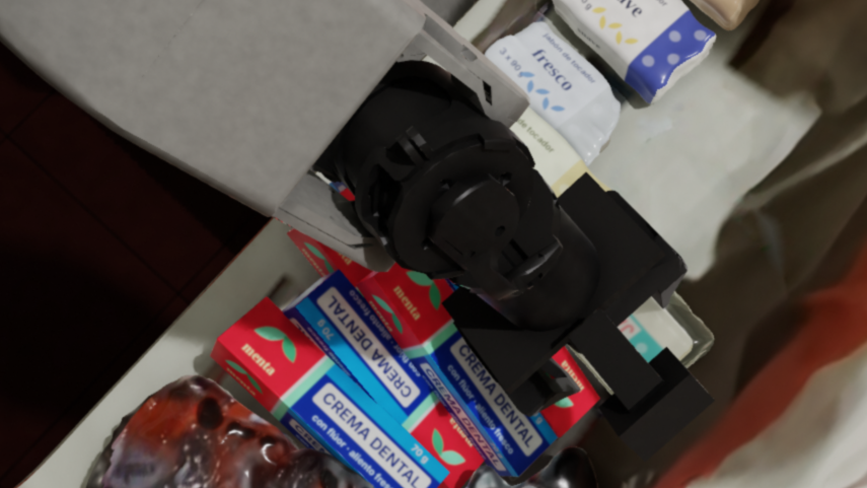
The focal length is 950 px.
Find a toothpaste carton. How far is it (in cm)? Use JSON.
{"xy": [388, 366], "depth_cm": 53.9}
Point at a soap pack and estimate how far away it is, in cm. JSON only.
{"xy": [636, 32], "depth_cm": 58.0}
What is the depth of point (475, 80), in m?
0.347
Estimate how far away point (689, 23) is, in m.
0.582
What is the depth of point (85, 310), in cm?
114.4
